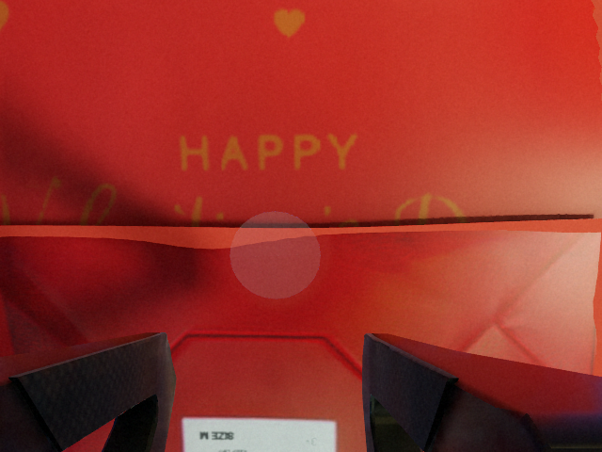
The estimated distance from the clear round sticker at pixel 259,256 to pixel 348,185 is 3.1 cm.
distance from pixel 150,230 to pixel 328,170 is roughly 5.1 cm
The depth of pixel 174,183 is 16.6 cm.
Measured from the camera, the clear round sticker at pixel 259,256 is 15.9 cm away.
From the lens, pixel 328,170 is about 16.3 cm away.
